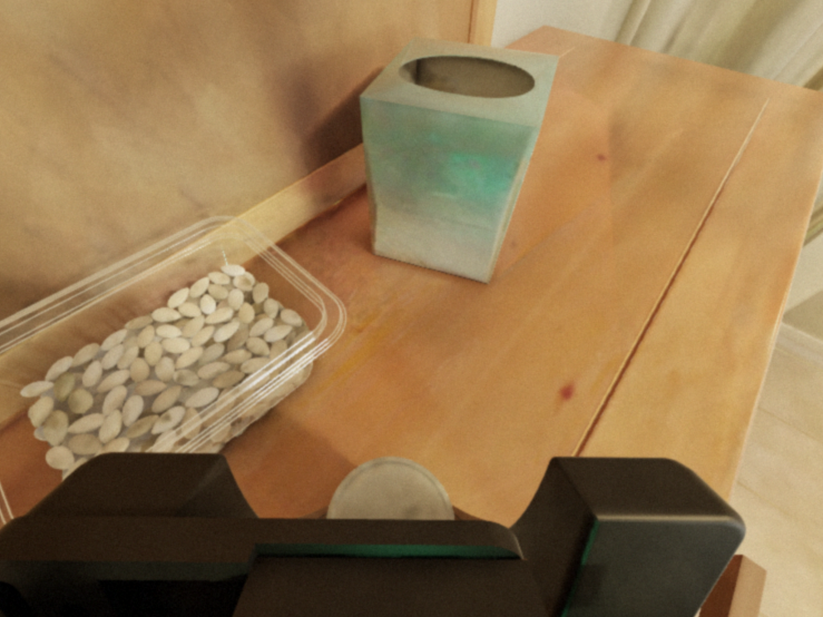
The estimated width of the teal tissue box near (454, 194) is 4.4 inches.
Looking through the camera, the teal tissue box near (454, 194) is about 9.6 inches away.
